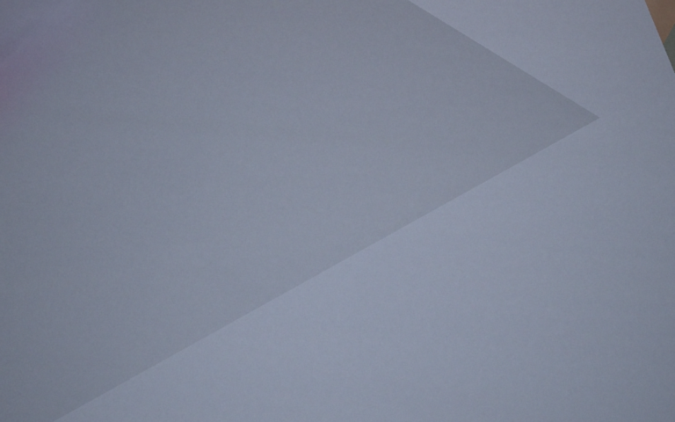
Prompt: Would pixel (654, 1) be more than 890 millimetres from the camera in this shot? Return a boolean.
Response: false

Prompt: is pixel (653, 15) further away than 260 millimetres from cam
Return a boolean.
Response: true

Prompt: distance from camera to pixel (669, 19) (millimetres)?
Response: The distance between the lens and pixel (669, 19) is 631 millimetres.

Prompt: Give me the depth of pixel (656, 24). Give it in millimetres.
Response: From the lens, pixel (656, 24) is about 634 millimetres away.

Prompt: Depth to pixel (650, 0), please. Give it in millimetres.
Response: The distance from the camera to pixel (650, 0) is 619 millimetres.

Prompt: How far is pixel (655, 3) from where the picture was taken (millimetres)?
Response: Seen from the camera, pixel (655, 3) lies at a depth of 620 millimetres.

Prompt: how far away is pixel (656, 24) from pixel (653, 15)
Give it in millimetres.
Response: Pixel (656, 24) lies at a distance from pixel (653, 15) of about 10 millimetres.

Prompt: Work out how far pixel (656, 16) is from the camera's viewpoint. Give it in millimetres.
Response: The distance from the camera to pixel (656, 16) is 628 millimetres.

